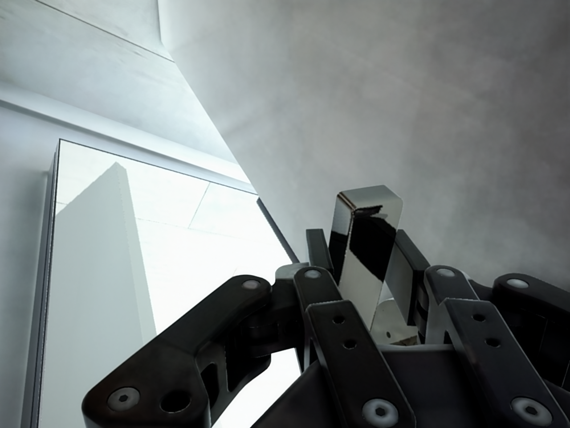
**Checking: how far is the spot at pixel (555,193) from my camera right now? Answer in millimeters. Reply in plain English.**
The range from the camera to the spot at pixel (555,193) is 139 mm.

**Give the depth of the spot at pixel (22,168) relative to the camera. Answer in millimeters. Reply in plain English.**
In this image, the depth of the spot at pixel (22,168) is roughly 687 mm.

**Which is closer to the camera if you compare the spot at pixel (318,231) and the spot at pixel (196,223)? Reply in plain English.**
Of the two, the spot at pixel (318,231) and the spot at pixel (196,223), the one nearest the camera is the spot at pixel (318,231).

